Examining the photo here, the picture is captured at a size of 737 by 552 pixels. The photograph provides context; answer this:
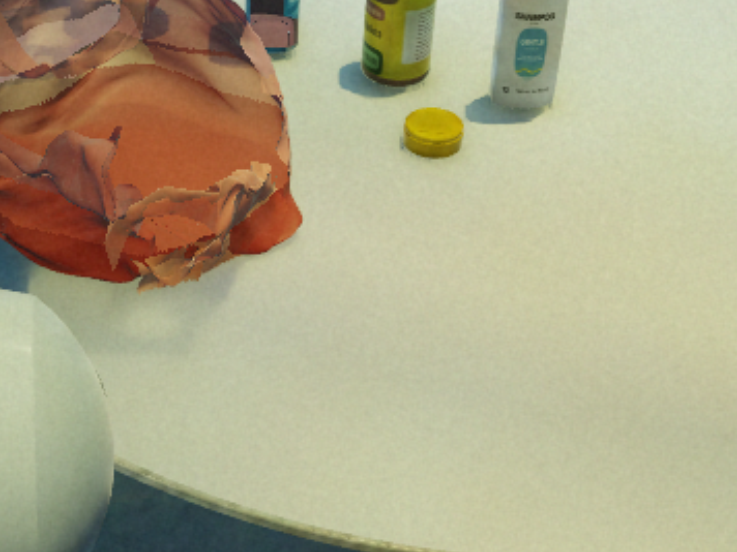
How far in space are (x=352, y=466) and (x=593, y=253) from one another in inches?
9.83

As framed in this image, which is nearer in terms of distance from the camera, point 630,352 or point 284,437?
point 284,437

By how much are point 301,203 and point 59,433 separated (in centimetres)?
66.6

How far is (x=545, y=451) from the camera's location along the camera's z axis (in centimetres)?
97.5

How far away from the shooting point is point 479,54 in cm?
130.4

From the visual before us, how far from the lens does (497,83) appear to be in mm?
1238

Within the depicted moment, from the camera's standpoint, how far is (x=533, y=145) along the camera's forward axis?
1.213 m

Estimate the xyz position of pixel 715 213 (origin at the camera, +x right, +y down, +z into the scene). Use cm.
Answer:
(22.3, -4.0, 116.3)

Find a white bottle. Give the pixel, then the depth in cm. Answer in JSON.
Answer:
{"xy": [526, 54], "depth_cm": 122.1}

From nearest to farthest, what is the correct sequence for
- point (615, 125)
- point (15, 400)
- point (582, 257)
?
point (15, 400) → point (582, 257) → point (615, 125)

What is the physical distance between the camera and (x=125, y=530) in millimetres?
2338

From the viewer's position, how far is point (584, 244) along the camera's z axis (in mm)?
1127

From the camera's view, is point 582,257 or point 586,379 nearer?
point 586,379

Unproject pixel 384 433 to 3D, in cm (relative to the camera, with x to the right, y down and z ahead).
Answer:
(0.8, 8.6, 97.8)

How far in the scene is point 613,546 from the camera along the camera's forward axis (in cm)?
92.3

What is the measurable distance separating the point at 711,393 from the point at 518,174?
9.06 inches

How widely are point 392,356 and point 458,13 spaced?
407mm

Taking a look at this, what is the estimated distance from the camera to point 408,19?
4.017ft
